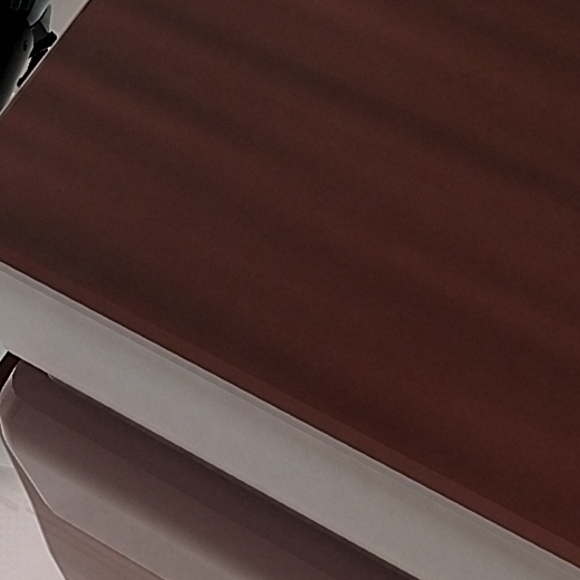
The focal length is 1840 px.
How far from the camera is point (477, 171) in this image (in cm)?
56.8

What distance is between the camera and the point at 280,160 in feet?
1.901

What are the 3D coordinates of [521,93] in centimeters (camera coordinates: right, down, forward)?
(7.1, -6.1, 57.9)

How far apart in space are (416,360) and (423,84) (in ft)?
0.318

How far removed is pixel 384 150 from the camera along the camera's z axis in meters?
0.576

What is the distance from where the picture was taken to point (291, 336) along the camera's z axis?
0.549 meters

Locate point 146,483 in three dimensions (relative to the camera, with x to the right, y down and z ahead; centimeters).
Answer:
(-5.3, 7.2, 68.0)

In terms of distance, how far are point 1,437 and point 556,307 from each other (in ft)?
0.943

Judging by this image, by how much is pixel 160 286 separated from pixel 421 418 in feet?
0.301

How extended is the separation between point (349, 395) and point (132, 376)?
0.293ft

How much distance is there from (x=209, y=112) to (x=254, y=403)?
0.103 m

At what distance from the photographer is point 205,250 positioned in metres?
0.567

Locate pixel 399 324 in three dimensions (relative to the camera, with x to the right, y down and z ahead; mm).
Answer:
(32, 10, 547)

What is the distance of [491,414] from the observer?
52.9 cm

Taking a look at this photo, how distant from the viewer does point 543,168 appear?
56.5 centimetres

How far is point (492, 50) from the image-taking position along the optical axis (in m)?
0.588

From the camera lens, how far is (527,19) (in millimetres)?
592
